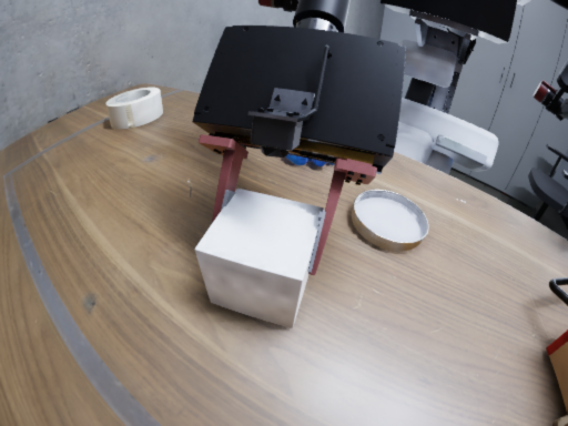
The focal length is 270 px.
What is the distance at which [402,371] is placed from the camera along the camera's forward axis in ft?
0.524

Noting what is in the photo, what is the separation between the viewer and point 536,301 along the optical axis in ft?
0.641

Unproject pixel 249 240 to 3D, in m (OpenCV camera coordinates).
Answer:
(-0.021, 0.017, 0.162)

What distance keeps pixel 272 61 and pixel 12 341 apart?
324 millimetres

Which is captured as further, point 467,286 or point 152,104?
point 152,104

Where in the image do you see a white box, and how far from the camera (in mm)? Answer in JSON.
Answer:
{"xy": [265, 251], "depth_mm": 156}

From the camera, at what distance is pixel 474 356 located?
16.2 cm

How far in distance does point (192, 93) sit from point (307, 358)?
2.071 feet

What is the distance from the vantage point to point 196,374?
0.503ft

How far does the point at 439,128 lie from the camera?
592 millimetres

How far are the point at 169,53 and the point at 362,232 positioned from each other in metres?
0.867

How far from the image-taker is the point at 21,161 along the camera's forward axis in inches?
13.91

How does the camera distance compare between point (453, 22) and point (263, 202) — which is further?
point (453, 22)

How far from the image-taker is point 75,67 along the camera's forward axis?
0.502 m

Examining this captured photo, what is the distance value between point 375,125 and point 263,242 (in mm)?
100

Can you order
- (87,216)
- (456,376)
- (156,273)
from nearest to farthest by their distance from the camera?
1. (456,376)
2. (156,273)
3. (87,216)

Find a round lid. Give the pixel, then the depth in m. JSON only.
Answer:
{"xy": [383, 212], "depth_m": 0.289}

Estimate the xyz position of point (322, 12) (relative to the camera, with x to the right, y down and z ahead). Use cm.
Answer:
(2.9, -15.4, 16.5)

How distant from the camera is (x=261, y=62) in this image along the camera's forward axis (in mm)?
169
